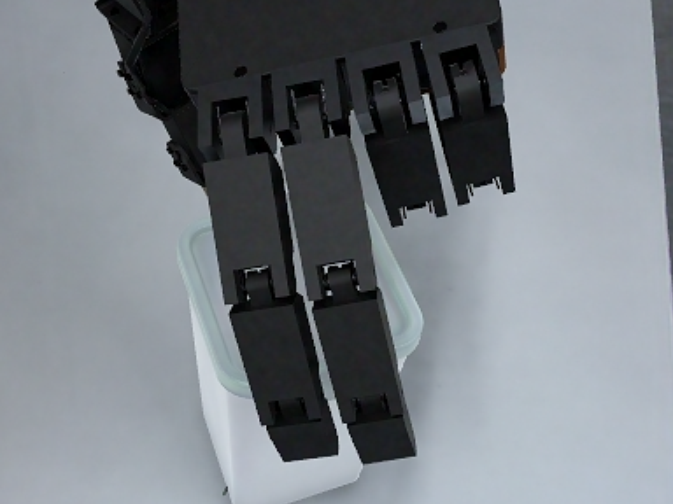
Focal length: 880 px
range to pixel (591, 343) (cm): 64
distance between pixel (326, 165) and pixel (551, 118) (cm): 51
pixel (56, 109) camera depth (cm): 72
pixel (107, 100) depth value (cm): 74
depth of pixel (530, 231) (cm): 70
point-to-point distance pixel (311, 168)–pixel (56, 109) (cm): 46
Distance (pixel (591, 343), pixel (107, 100)) (cm): 43
